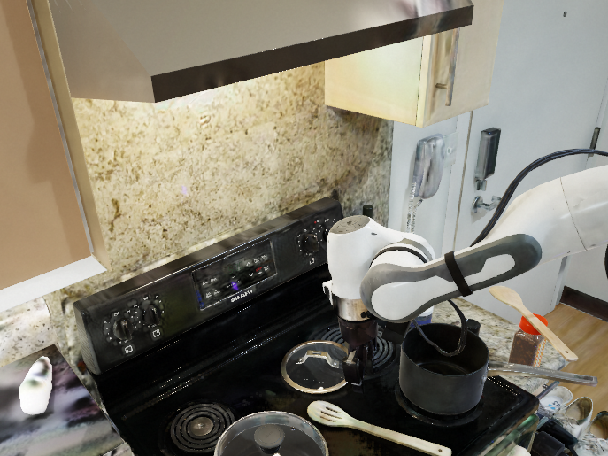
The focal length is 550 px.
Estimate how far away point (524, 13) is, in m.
1.755
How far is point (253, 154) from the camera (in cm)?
132.2
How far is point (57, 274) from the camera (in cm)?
79.3
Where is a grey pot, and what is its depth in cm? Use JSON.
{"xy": [471, 366], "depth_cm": 122.6}
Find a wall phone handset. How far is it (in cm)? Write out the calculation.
Location: (428, 158)
Opposite edges: (425, 199), (432, 134)
Size in pixels = √((432 - 425)² + (199 - 134)²) = 65 px
True size ≈ 20.0 cm
Depth = focal length · true size / size in pixels = 550 · 20.0 / 65 = 169.2 cm
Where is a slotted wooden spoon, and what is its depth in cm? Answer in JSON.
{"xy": [335, 418], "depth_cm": 117.8}
